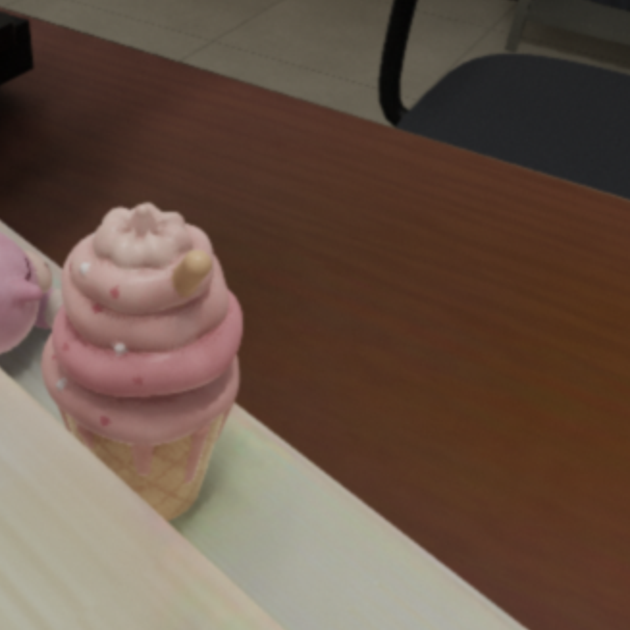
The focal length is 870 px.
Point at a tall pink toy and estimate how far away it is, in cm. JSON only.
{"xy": [176, 341], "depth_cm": 14.7}
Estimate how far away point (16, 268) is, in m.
0.198
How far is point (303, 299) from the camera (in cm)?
32.7
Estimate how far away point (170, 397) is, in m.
0.158
